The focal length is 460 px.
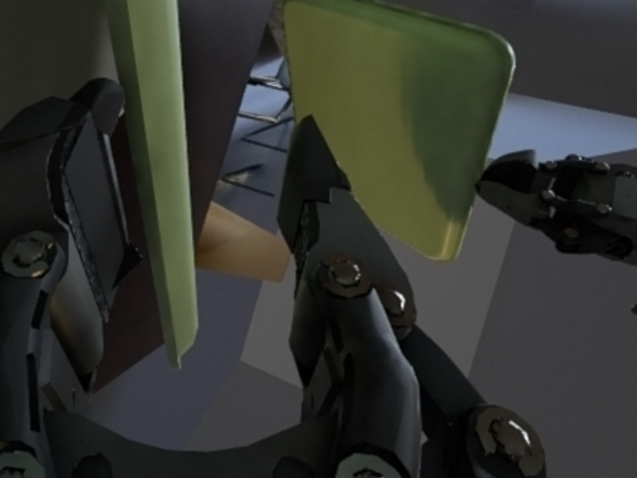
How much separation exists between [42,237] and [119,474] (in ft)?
0.121

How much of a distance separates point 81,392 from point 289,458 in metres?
0.045

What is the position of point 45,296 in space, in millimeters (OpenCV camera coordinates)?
(-44, 9, 67)

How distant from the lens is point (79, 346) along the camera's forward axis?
0.091m

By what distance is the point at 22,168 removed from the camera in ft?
0.231

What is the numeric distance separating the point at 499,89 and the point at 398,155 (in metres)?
0.126

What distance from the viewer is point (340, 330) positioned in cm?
8.1

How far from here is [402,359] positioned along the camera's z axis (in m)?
0.074

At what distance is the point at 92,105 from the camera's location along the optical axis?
0.266 ft

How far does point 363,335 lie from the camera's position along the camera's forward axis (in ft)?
0.258

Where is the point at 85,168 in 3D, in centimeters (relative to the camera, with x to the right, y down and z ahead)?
(-4.8, -1.5, 8.3)

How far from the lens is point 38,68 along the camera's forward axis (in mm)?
194

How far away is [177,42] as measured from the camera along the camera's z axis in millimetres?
99
